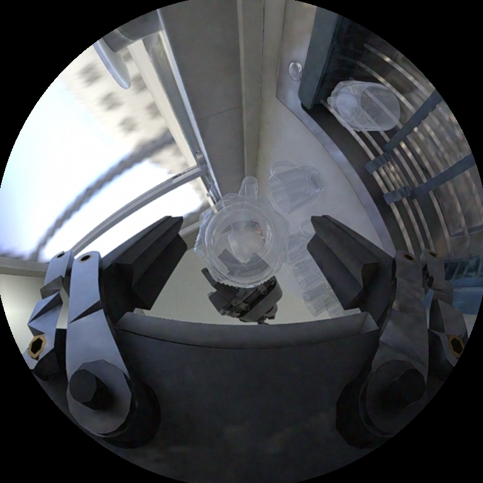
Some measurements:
[request] Give the fingertip-relative position of the spot at (365, 148), gripper frame. Give it in meters. Format: JSON Count left and up and forward as positive.
[reply] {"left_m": -0.169, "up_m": 0.086, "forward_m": 0.110}
[request] need to line the fingers up with the spot at (330, 80), which way, left or right? Format: JSON
[reply] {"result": "right"}
[request] The gripper tips — how far from the spot at (227, 311)? Give it in meters. Format: JSON
[reply] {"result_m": 0.136}
